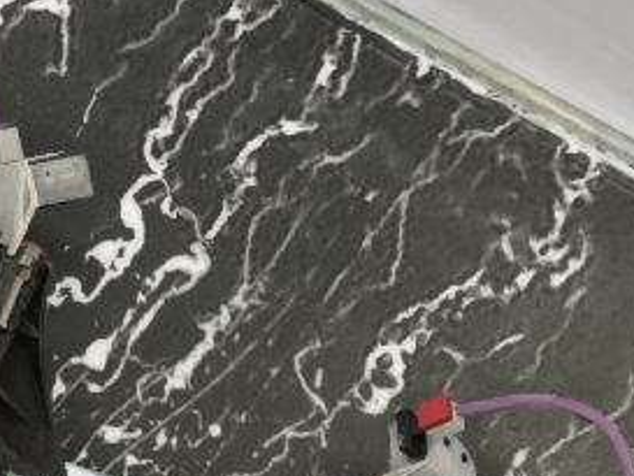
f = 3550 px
Find the distance between the point at <284, 200> and the point at <512, 103>. Report lengths in feet.
0.5 ft.

Depth to the point at <94, 219>, please. Report lengths in feet.
6.6 ft.

I need to know if the point at <110, 256> is closer than 10 ft to the camera. Yes or no?
Yes.

Given 9.4 ft, is the point at <344, 140> nearer the camera than that? Yes or no?
Yes.

